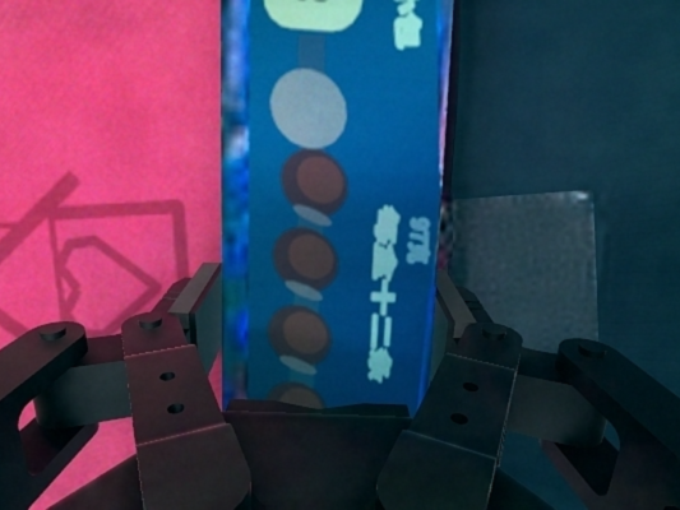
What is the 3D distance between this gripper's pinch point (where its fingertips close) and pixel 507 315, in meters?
0.065

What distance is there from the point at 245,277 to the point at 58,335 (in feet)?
0.131

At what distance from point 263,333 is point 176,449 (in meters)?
0.056

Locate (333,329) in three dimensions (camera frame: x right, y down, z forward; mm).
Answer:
(-2, 17, 118)

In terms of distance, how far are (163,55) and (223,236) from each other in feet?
0.243

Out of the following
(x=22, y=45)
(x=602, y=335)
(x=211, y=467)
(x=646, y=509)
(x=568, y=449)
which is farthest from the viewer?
(x=602, y=335)

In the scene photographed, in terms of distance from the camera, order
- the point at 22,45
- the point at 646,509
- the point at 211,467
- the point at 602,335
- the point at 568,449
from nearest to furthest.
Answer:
the point at 211,467
the point at 646,509
the point at 568,449
the point at 22,45
the point at 602,335

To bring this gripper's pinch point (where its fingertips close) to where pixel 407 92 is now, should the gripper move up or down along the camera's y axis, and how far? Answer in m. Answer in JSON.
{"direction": "up", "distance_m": 0.048}

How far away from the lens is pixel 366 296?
11.7 centimetres

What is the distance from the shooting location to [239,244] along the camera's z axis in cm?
11.4

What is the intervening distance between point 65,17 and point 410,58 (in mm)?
110

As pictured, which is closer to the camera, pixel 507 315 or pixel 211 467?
pixel 211 467

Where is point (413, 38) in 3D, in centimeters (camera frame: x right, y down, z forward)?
(1.6, -4.6, 10.8)

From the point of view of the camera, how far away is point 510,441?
181 millimetres

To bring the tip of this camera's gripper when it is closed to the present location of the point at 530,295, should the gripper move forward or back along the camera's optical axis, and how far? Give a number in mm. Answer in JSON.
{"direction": "forward", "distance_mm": 19}

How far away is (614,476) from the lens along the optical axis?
0.090 meters

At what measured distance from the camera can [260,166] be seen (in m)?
0.112

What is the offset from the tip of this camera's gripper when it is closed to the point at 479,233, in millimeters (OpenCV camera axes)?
(51, -20, 15)

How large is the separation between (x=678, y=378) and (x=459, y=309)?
107 millimetres

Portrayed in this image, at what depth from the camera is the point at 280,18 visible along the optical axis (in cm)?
10.7

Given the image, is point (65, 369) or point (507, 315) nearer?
point (65, 369)

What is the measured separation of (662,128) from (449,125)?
68mm

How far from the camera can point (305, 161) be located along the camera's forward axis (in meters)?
0.112

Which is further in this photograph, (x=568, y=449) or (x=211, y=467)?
(x=568, y=449)

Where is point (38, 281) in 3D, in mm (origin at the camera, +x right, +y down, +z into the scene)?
(-99, 9, 163)

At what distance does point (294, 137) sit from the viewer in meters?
0.111

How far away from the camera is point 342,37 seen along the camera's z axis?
0.353 ft
